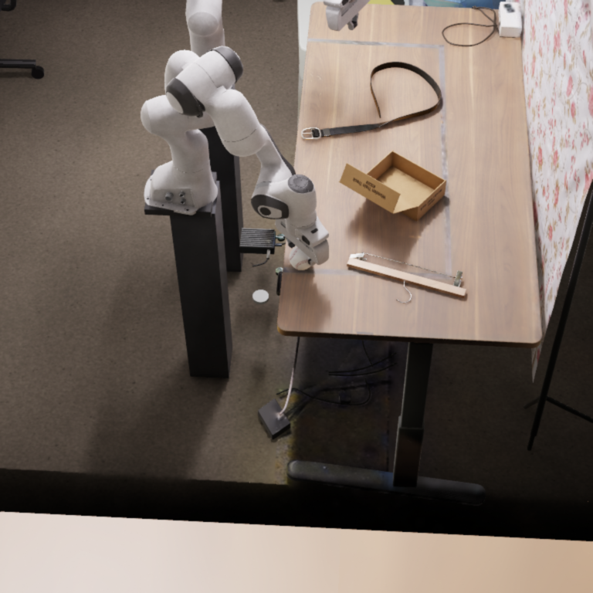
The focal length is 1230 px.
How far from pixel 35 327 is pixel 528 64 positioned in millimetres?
2013

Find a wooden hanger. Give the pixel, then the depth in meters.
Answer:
[358,259], 3.618 meters

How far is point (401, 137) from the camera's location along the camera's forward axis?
395.7 cm

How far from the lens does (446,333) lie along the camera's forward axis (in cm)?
345.7

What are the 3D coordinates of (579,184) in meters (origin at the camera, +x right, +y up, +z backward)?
(0.746, 0.294, -3.252)

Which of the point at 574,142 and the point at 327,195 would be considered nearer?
the point at 574,142

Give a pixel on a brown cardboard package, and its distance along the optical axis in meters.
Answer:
(395, 187), 3.814 meters

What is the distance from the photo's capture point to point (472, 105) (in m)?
4.051

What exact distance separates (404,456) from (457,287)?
688mm

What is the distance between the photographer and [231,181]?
14.295 feet

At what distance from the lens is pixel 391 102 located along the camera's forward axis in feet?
13.333

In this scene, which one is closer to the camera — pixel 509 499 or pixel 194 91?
pixel 194 91

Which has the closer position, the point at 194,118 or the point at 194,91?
the point at 194,91

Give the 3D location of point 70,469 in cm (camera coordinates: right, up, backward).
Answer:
(-76.8, -58.9, -419.3)

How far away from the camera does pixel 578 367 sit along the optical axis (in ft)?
14.593

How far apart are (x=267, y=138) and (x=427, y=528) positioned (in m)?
1.474

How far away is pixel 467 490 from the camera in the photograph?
4094 mm

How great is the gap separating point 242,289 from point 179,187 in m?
1.055

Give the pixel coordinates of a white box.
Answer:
(513, 9)

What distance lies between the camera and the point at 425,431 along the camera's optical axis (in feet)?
14.043

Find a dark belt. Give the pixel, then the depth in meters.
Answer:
[329, 133], 3.958 meters
